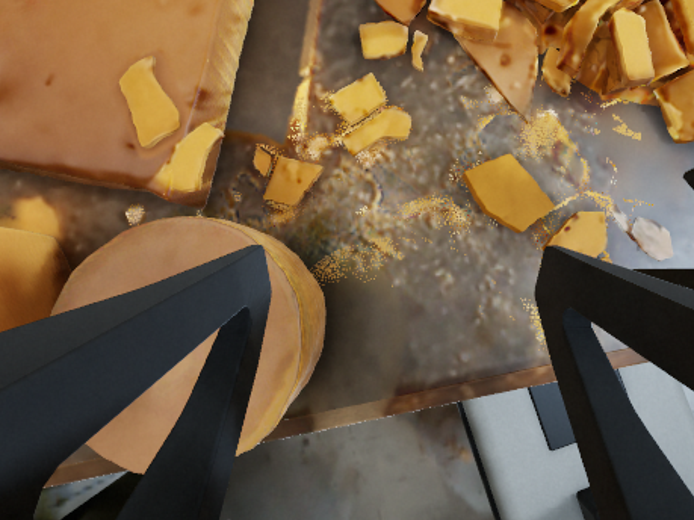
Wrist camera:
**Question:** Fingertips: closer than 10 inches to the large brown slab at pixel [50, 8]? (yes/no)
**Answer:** No

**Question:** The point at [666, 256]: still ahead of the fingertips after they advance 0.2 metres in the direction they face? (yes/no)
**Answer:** No

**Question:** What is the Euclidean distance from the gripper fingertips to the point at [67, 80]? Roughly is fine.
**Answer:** 28 centimetres

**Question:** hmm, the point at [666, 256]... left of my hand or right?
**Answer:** Right

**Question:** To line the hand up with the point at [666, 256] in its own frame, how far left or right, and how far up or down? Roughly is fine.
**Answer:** 20 centimetres to the right, then 11 centimetres down

